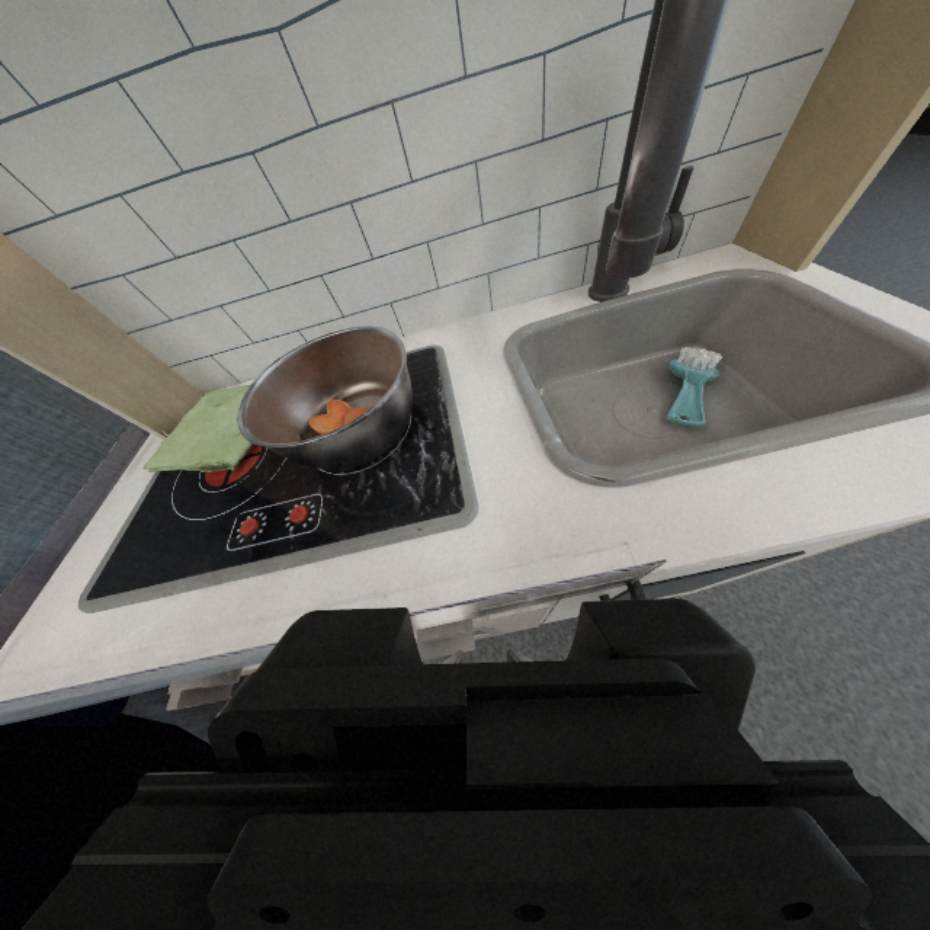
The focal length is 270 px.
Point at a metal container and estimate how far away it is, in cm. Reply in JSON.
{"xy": [371, 371], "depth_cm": 24.0}
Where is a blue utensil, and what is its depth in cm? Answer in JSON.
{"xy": [688, 369], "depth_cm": 25.2}
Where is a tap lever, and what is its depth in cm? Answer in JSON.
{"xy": [676, 237], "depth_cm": 22.7}
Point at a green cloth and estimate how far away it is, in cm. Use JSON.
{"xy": [196, 442], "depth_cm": 24.5}
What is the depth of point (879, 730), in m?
0.482
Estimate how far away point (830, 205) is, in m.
0.204
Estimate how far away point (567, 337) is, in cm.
26.5
